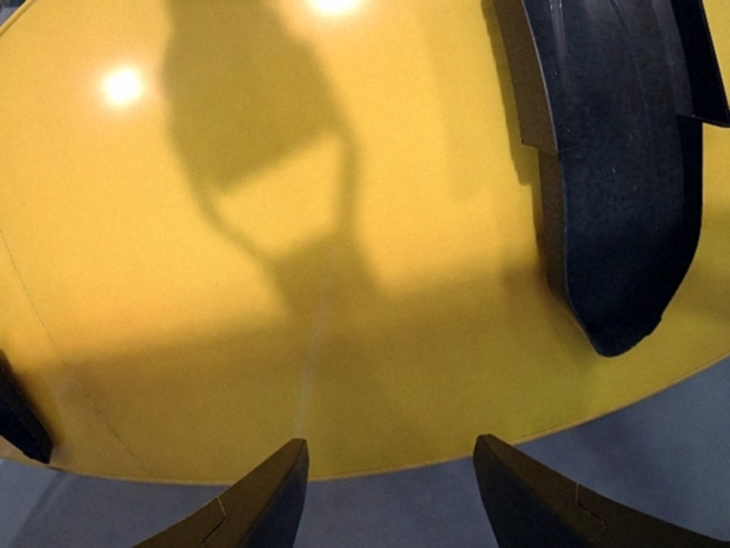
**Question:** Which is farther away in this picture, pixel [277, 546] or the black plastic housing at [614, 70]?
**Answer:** the black plastic housing at [614, 70]

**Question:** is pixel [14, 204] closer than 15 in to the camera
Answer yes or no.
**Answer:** yes

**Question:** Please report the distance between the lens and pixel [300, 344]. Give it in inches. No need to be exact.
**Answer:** roughly 10 in

